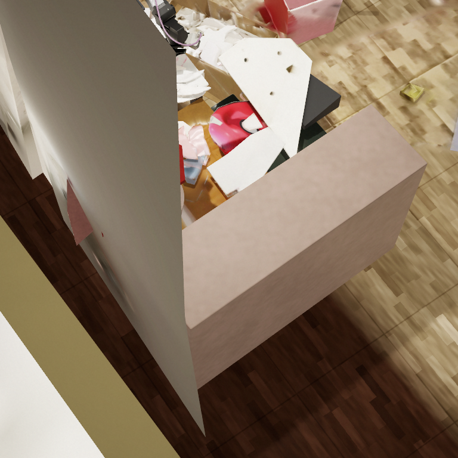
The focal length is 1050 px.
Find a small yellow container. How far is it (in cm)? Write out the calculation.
Location: (412, 89)
Opposite edges: (404, 88), (419, 96)
Size in pixels = √((419 − 404)² + (96 − 88)²) = 17 px
Physical size ≈ 8.6 cm
Depth = focal length × physical size ÷ size in pixels = 1050 × 8.6 ÷ 17 = 531.2 cm
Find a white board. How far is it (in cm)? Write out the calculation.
Location: (259, 74)
Opposite edges: (254, 107), (311, 65)
Size in pixels = √((311 − 254)² + (107 − 65)²) = 71 px
Physical size ≈ 30.1 cm
Depth = focal length × physical size ÷ size in pixels = 1050 × 30.1 ÷ 71 = 445.1 cm
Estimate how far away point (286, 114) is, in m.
4.372
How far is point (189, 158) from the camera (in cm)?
434.2
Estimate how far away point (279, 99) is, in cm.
439.9
